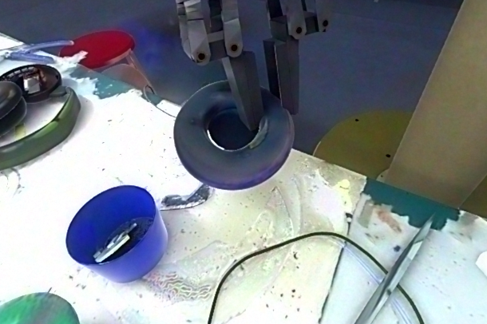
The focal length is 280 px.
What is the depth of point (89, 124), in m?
0.369
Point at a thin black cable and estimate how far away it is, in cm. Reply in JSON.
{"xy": [327, 234], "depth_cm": 24.1}
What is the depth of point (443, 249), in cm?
23.2
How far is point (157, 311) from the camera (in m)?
0.208
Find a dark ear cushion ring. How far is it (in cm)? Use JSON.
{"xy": [239, 157], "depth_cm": 16.8}
